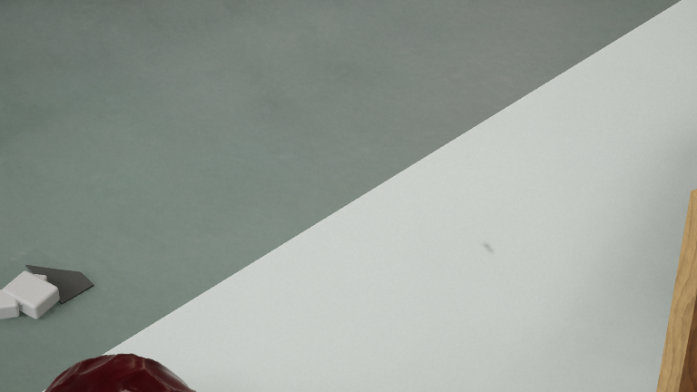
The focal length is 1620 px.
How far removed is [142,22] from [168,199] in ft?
1.23

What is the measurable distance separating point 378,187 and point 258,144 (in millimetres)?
1185

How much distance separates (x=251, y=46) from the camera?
7.124 ft

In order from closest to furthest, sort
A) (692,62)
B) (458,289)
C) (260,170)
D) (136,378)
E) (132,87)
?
(136,378), (458,289), (692,62), (260,170), (132,87)

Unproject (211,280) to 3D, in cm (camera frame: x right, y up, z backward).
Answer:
(-15.6, -9.6, -183.4)

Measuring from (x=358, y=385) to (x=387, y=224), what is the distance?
109 millimetres

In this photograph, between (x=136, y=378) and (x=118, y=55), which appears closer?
(x=136, y=378)

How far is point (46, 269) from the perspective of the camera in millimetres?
1846

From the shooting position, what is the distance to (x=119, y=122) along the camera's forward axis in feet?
6.74

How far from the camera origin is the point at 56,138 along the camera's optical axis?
2029mm

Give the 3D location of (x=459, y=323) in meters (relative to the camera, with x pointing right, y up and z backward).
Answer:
(0.053, -0.060, -0.765)

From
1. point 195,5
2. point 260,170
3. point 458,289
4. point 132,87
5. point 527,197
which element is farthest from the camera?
point 195,5

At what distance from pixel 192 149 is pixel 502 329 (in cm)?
128.3

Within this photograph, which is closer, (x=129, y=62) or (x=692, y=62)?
(x=692, y=62)

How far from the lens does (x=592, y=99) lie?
2.929ft

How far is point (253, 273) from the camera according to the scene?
2.597 ft

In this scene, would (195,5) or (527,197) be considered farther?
(195,5)

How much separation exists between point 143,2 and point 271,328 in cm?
154.6

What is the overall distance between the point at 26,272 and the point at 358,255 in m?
1.08

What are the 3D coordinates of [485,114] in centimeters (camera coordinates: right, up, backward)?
(17.5, 10.3, -205.6)

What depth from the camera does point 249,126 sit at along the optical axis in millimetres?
2043

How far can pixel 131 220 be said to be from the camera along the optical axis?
1.91 meters

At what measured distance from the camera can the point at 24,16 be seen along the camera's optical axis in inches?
87.78
